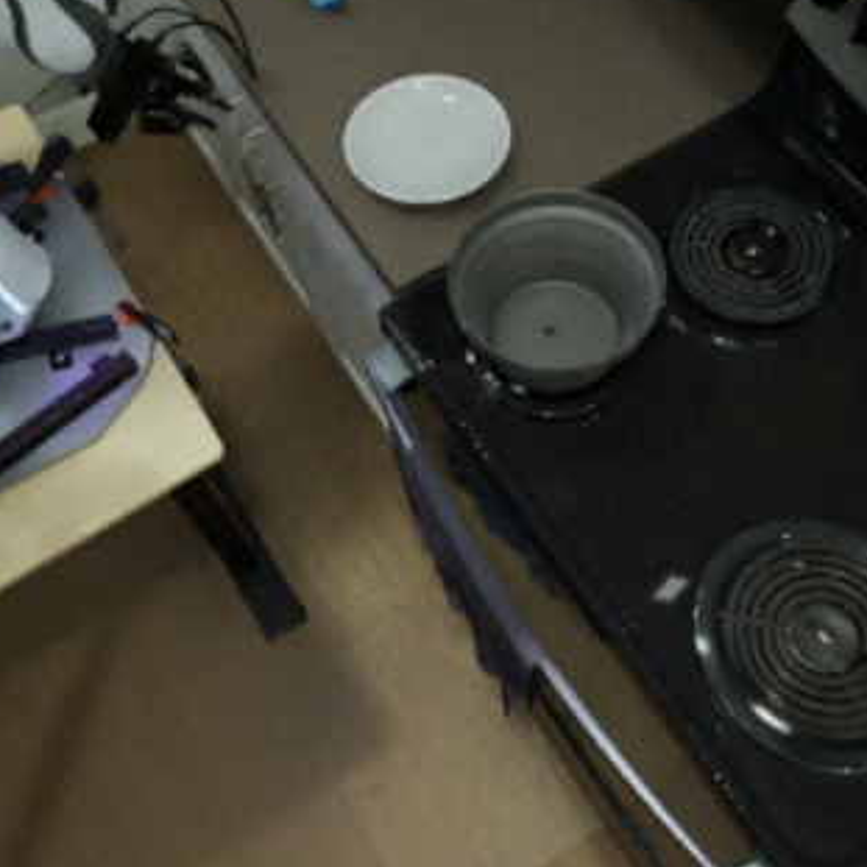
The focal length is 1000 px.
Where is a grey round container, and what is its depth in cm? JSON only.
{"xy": [536, 271], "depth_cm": 111.7}
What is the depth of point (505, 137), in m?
1.206
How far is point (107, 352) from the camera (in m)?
1.247
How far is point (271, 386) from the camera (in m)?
2.156
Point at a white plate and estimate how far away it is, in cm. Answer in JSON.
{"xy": [416, 112], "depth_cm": 125.3}
